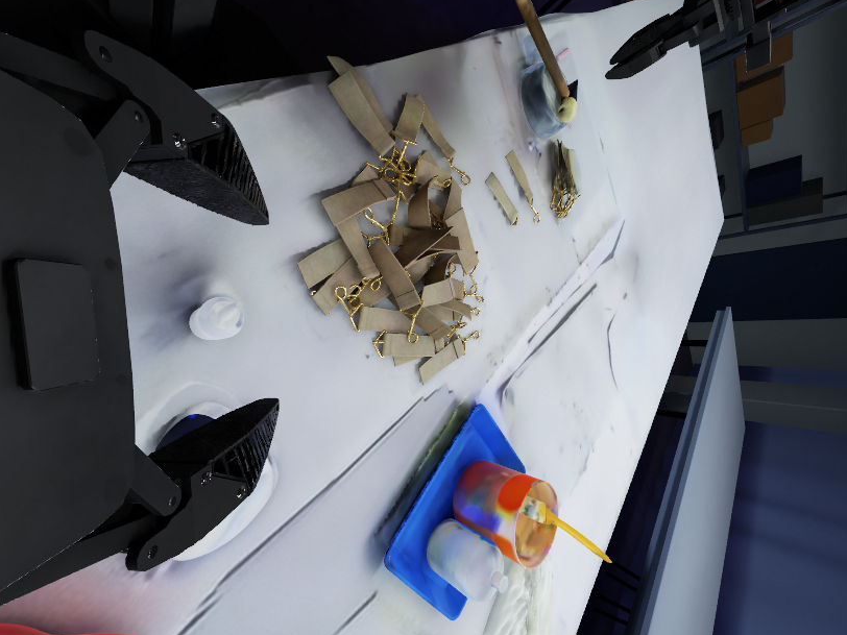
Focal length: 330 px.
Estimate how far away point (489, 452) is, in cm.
64.4
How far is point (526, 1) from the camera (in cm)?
60.7
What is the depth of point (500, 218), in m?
0.669
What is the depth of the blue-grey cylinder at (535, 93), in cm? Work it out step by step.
Physical size ≈ 14.3 cm
Endpoints: (524, 71), (555, 133)
Size in pixels = √((555 − 524)² + (133 − 71)²) = 69 px
Distance from the camera = focal length × physical size / size in pixels = 330 × 14.3 / 69 = 68.4 cm
